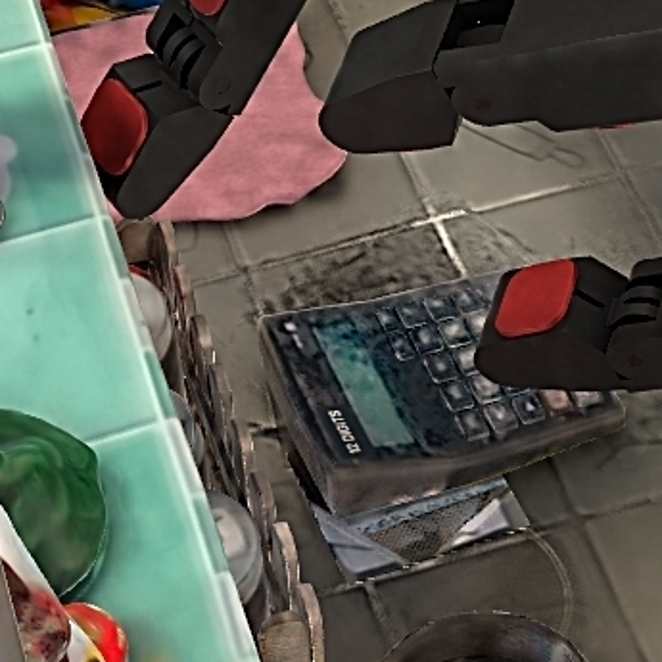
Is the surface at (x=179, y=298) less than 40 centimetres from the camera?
no
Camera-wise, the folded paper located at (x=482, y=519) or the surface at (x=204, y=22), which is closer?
the surface at (x=204, y=22)
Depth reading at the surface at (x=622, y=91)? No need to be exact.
roughly 79 centimetres
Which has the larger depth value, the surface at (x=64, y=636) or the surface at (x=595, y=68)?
the surface at (x=595, y=68)
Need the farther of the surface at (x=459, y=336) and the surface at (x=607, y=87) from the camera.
the surface at (x=459, y=336)
